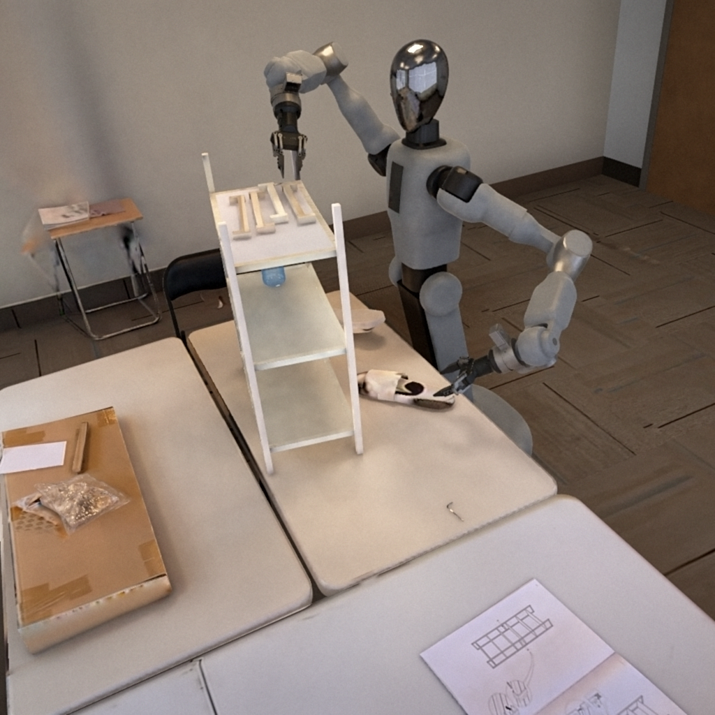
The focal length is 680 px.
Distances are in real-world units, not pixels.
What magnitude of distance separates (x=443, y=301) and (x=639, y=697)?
1.289 meters

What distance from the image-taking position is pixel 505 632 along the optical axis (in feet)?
4.336

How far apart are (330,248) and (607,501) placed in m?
1.695

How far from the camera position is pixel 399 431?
1.859m

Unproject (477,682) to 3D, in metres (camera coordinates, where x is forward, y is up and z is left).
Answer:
(1.238, -0.588, -0.217)

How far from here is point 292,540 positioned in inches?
100.74

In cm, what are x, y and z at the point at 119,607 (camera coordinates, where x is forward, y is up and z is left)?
(141.3, -51.6, 49.1)

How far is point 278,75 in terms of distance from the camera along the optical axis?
5.741 ft

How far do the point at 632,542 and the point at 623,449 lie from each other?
50.8cm

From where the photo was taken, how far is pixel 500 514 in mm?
1589

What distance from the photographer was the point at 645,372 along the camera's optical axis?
3.283 meters

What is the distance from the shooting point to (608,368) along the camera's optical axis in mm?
3333

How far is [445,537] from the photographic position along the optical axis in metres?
1.542

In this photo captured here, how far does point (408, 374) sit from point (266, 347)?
0.575 meters

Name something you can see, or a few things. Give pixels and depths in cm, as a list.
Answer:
- brown cardboard box [55, 562]: 146.3 cm
- off-white shelf rack [295, 370]: 202.1 cm
- white paper slip [33, 458]: 175.9 cm
- white slipper [378, 379]: 198.0 cm

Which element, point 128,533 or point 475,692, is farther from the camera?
point 128,533

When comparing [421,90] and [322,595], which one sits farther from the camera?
[322,595]

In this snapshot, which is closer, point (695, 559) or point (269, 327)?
point (269, 327)
